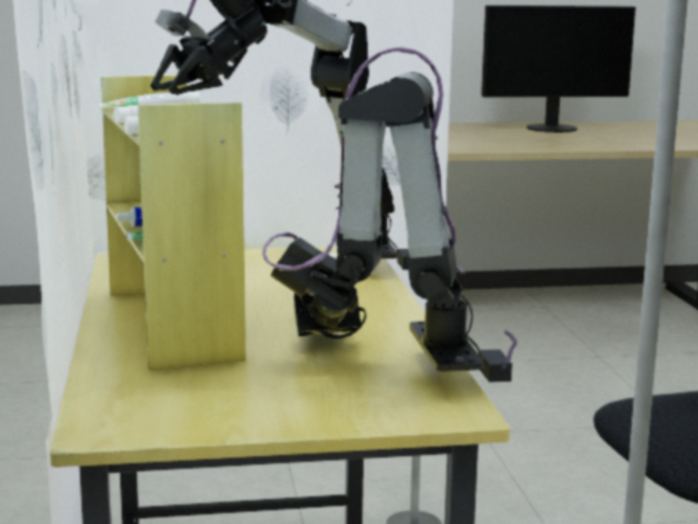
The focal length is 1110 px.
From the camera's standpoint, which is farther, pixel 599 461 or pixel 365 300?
pixel 599 461

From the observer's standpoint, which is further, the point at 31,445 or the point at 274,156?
the point at 31,445

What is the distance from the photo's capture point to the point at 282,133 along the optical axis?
2.36 m

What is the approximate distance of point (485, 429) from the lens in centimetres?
148.4

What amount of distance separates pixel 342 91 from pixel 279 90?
0.28 meters

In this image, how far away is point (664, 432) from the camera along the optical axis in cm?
214.5

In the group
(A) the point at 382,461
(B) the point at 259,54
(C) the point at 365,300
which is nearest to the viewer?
(C) the point at 365,300

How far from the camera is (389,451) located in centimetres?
151.9

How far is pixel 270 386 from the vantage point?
1.62m

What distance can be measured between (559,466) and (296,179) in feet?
4.15

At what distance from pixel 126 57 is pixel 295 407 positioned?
101.6 cm

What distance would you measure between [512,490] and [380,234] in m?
1.51

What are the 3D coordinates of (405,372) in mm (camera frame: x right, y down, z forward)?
(86, 168, 1686)

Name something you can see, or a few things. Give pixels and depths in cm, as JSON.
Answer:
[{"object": "light wooden shelf", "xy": [192, 148], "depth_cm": 161.2}]

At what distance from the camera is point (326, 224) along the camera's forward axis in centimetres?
243.2

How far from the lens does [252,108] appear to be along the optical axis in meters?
2.33

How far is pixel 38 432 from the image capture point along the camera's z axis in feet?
10.85

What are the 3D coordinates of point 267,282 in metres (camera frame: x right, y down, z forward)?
(-0.157, 0.040, 2.148)
